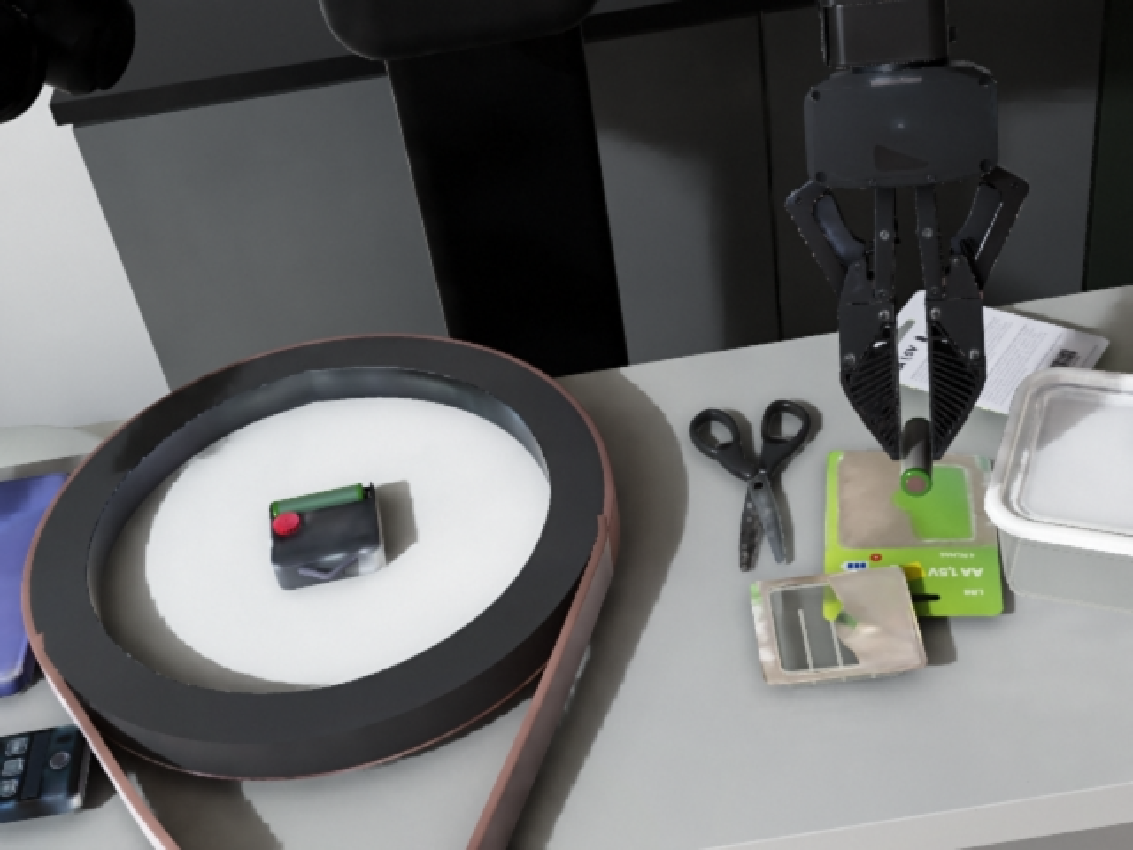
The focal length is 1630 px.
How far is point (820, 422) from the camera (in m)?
0.909
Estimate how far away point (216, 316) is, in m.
2.036
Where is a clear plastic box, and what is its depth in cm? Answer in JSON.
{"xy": [1059, 581], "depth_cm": 76.8}
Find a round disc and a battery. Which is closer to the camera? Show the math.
Round disc: pixel (255, 617), depth ~ 83.0 cm
Battery: pixel (921, 452), depth ~ 73.5 cm
Compare the depths: 73.5 < 83.0
Answer: battery
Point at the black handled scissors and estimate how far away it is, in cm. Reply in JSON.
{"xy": [730, 457], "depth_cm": 88.4}
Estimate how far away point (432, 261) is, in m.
1.331
